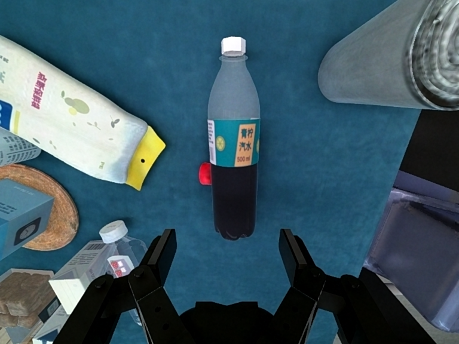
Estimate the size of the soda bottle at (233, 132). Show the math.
Actual span ≈ 22.9 cm
Endpoints: (229, 240), (237, 37)
Apparent span = √((237 - 229)² + (240 - 37)²) = 203 px
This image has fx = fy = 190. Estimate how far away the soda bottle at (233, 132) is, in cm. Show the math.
Depth = focal length × actual span / apparent span = 190 × 22.9 / 203 = 21.4 cm
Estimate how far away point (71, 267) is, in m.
0.256
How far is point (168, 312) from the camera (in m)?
0.082
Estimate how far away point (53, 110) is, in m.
0.206
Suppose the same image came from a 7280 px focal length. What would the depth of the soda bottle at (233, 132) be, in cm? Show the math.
Depth = focal length × actual span / apparent span = 7280 × 22.9 / 203 = 821.2 cm
